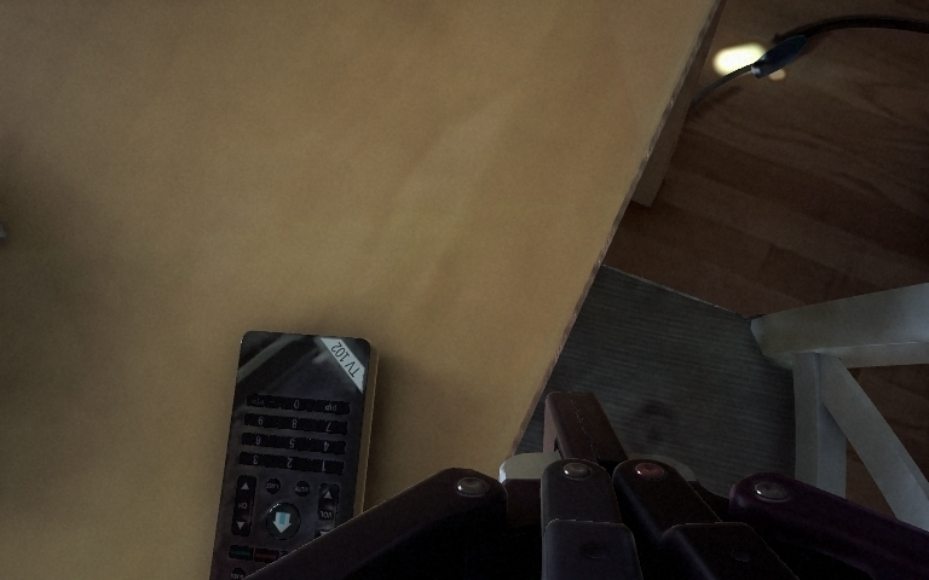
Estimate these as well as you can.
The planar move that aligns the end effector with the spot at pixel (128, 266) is 175 mm to the left and 3 mm up.
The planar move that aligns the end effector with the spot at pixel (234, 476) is 112 mm to the left and 66 mm down.
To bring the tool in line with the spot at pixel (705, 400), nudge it right.
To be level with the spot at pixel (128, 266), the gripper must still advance 174 mm.
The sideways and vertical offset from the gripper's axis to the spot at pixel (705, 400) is 161 mm to the right and 136 mm down.
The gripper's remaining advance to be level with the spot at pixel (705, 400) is 345 mm.
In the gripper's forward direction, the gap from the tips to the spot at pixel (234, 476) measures 103 mm.
